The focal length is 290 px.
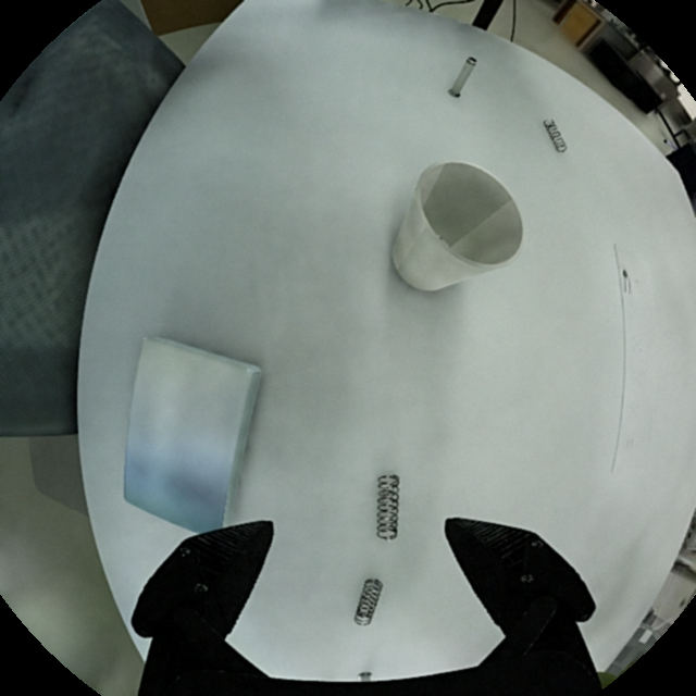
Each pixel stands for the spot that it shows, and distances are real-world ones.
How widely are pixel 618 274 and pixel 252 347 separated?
415 mm

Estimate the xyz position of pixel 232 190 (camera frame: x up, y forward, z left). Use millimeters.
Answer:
(128, 203, 94)

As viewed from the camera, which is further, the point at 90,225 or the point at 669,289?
the point at 669,289

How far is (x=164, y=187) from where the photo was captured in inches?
7.73

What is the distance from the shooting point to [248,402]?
171mm

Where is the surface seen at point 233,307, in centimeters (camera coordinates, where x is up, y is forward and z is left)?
(2.9, 19.8, 8.2)

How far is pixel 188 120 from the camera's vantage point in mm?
202

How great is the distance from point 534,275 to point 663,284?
341mm

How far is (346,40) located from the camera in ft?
0.752

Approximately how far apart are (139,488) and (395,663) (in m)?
0.327

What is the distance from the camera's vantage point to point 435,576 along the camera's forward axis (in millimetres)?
201

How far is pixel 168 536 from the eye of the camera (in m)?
0.179

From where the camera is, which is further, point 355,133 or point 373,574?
point 355,133

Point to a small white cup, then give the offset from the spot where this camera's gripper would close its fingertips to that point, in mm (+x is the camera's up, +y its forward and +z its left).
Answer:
(446,200), offset (197, 20, -60)

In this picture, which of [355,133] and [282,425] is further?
[355,133]

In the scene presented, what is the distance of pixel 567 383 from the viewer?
0.740 feet

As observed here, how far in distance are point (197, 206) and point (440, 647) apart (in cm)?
50.9

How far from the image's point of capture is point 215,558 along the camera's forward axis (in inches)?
3.41
